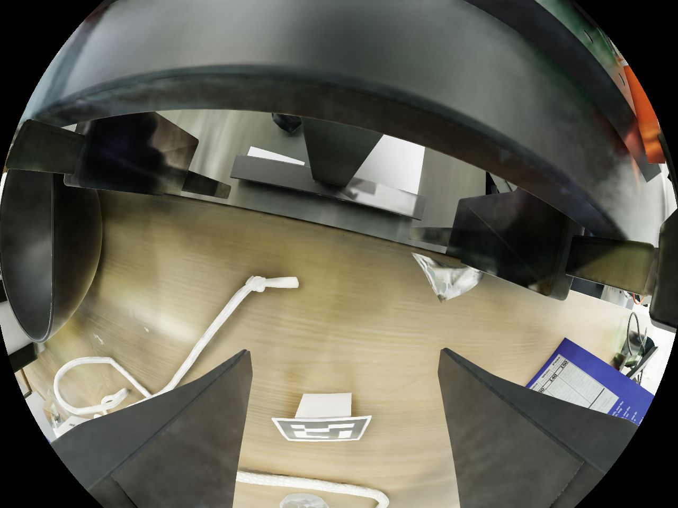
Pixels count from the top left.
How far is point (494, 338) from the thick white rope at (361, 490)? 22.6 cm
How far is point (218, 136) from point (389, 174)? 58.2 cm
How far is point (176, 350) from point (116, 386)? 13.3 cm
